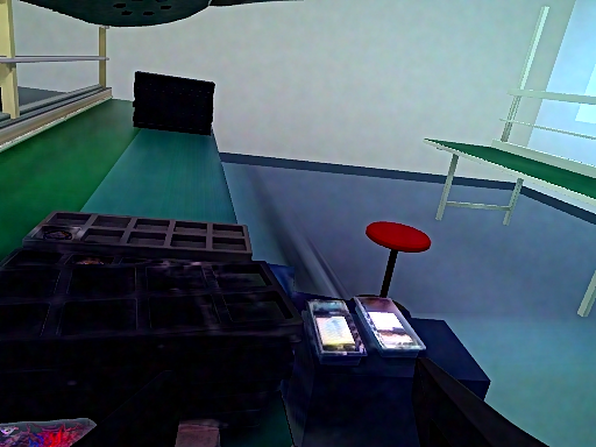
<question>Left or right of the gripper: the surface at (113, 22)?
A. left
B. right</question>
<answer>A</answer>
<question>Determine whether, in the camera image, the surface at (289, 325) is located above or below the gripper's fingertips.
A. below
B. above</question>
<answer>B</answer>
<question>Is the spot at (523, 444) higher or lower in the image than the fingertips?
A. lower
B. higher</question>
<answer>A</answer>
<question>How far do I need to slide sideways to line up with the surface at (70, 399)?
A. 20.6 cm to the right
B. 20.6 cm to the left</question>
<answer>B</answer>
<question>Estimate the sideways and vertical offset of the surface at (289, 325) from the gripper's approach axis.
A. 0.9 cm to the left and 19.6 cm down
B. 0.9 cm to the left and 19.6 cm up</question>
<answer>A</answer>
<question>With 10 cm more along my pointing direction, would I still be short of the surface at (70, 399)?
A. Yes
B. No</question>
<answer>A</answer>
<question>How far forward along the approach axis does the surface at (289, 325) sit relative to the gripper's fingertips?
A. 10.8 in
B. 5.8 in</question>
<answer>A</answer>
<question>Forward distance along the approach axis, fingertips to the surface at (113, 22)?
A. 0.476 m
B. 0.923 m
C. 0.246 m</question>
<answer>C</answer>
